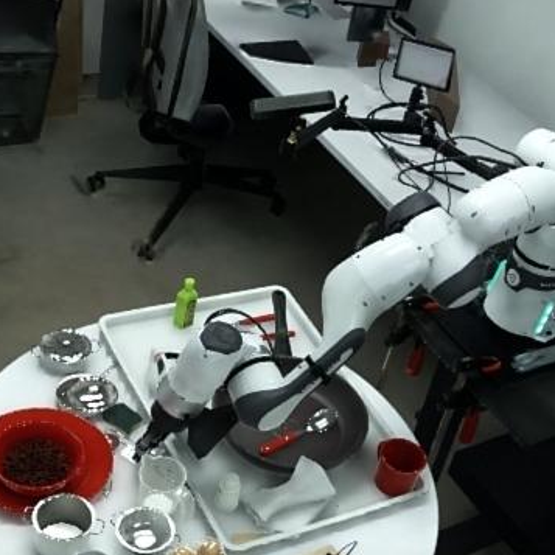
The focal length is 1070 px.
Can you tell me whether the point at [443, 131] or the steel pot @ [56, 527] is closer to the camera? the steel pot @ [56, 527]
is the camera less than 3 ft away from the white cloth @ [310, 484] no
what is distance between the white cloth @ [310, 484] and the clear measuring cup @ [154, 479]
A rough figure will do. 1 ft
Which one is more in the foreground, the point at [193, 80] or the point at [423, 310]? the point at [423, 310]
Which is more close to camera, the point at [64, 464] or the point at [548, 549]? the point at [64, 464]
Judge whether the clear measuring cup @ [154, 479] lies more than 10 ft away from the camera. no
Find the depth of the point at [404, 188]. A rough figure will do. 10 ft
